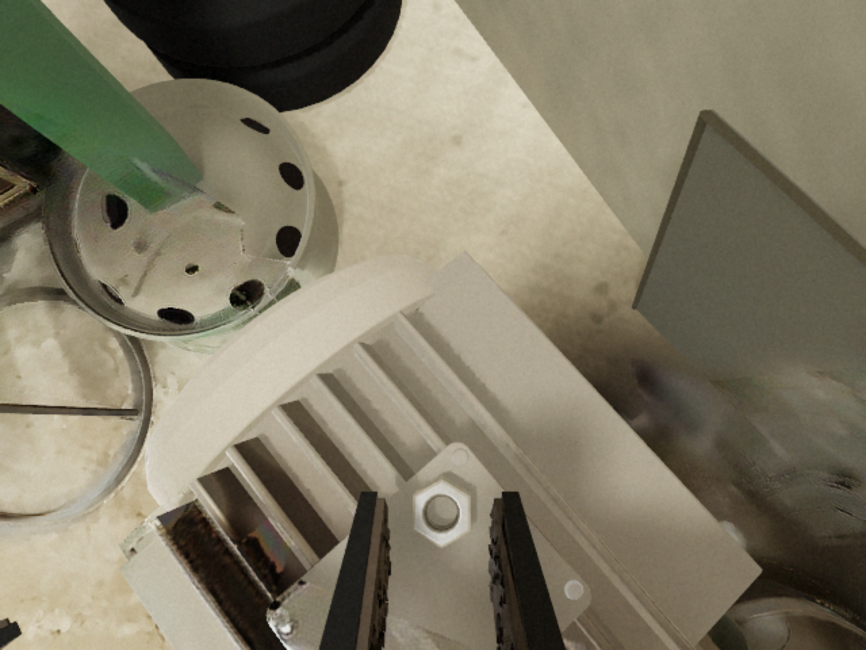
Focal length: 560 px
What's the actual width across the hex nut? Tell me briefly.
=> My estimate is 15 millimeters.
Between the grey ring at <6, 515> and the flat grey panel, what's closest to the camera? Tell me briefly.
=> The flat grey panel sits closer.
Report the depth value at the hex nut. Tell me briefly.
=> I'd say 150 millimeters.
